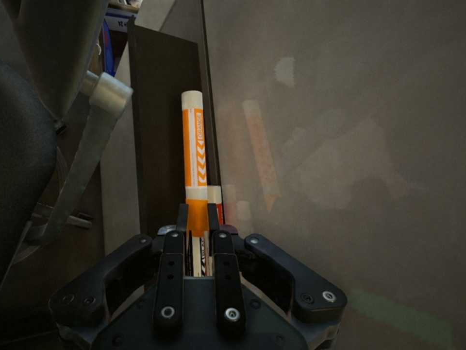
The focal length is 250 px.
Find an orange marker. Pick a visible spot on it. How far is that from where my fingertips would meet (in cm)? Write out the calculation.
Where the fingertips would meet: at (198, 215), depth ≈ 19.9 cm
Orange marker: at (194, 118), depth ≈ 20.9 cm
Ahead = object depth - fingertip depth = 20.9 - 19.9 = 1.0 cm
Right of the fingertips ≈ -0.3 cm
Down from the fingertips ≈ -8.0 cm
Straight-line distance = √(ahead² + right² + down²) = √(1.0² + (-0.3)² + (-8.0)²) = 8.1 cm
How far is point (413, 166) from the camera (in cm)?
11.0
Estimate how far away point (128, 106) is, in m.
0.572
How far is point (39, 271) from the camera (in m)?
0.912
